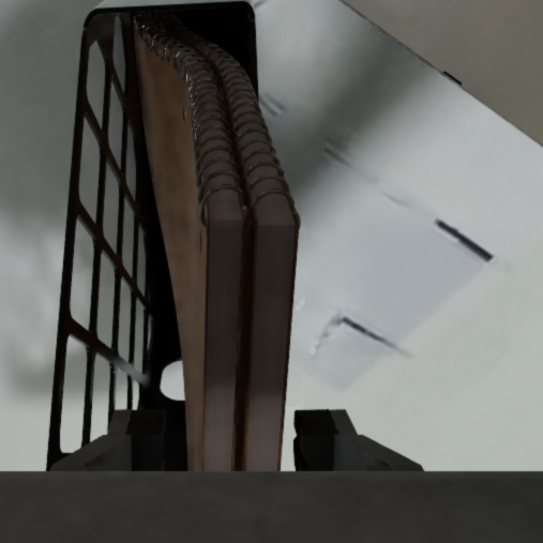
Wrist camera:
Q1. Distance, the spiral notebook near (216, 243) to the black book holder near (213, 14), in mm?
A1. 261 millimetres

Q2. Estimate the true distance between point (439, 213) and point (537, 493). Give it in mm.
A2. 314 millimetres

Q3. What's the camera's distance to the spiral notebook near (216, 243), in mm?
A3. 149 millimetres

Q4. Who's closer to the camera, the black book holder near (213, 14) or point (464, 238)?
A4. The black book holder near (213, 14)

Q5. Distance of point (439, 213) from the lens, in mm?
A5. 447 millimetres

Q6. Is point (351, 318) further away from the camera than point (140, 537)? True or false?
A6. True

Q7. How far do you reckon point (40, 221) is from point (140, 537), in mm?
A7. 346 millimetres

